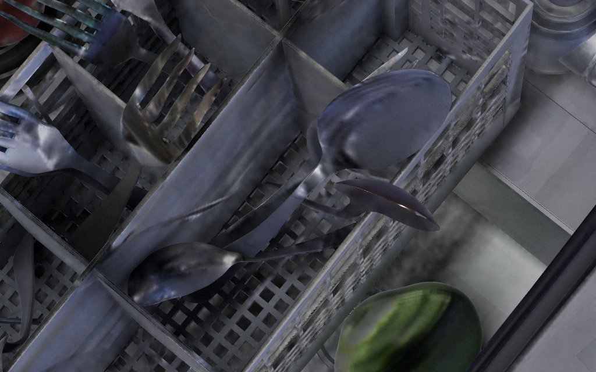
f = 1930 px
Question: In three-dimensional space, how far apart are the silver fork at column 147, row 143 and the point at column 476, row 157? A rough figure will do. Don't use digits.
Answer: seventeen centimetres

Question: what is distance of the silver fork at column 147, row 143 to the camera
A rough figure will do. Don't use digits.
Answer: seventy-three centimetres

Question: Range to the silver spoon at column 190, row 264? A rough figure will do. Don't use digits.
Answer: seventy-seven centimetres

